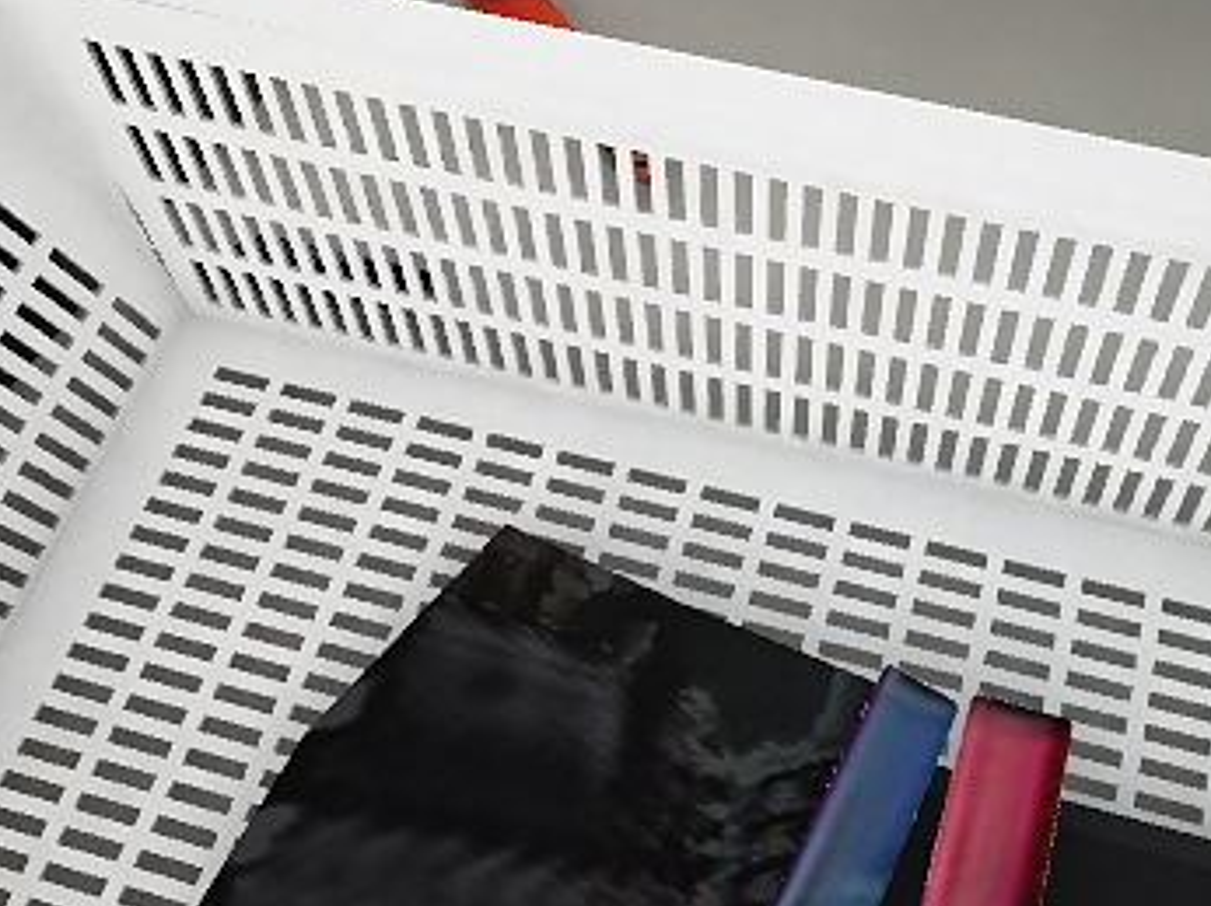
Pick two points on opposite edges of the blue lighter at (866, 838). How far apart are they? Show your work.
Real size ≈ 1.9 cm
Opposite edges: (815, 814), (899, 854)
Size in the image = √((899 − 815)² + (854 − 814)²) = 93 px
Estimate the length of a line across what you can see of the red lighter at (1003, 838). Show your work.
Real size ≈ 2.2 cm
Opposite edges: (942, 828), (1049, 847)
Size in the image = √((1049 − 942)² + (847 − 828)²) = 109 px
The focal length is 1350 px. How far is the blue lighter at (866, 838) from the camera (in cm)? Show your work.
Distance from the camera = focal length × real size ÷ size in the image = 1350 × 1.9 ÷ 93 = 27.6 cm
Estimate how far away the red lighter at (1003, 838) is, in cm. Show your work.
Distance from the camera = focal length × real size ÷ size in the image = 1350 × 2.2 ÷ 109 = 27.2 cm
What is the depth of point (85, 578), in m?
0.341
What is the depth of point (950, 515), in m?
0.345
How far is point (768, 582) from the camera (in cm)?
33.7
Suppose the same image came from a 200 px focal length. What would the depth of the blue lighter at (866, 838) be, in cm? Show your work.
Distance from the camera = focal length × real size ÷ size in the image = 200 × 1.9 ÷ 93 = 4.1 cm
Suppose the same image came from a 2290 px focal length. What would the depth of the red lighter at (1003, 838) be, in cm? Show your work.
Distance from the camera = focal length × real size ÷ size in the image = 2290 × 2.2 ÷ 109 = 46.2 cm
